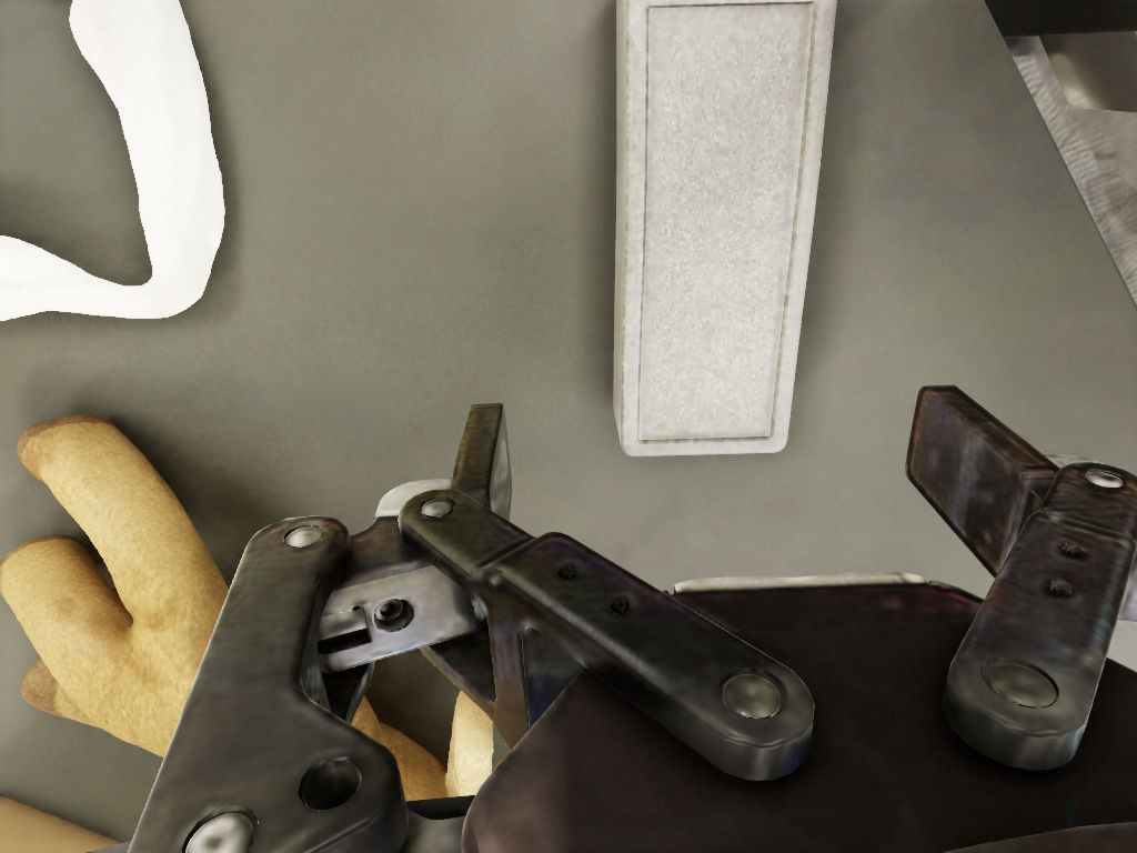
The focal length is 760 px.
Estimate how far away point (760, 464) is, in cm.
26.4
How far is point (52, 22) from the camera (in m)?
0.20
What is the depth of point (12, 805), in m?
0.32
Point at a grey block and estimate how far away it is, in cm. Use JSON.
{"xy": [687, 217], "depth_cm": 19.9}
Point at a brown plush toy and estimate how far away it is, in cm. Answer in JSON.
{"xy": [156, 649], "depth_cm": 21.2}
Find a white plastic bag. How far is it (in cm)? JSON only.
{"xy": [168, 107], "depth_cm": 19.9}
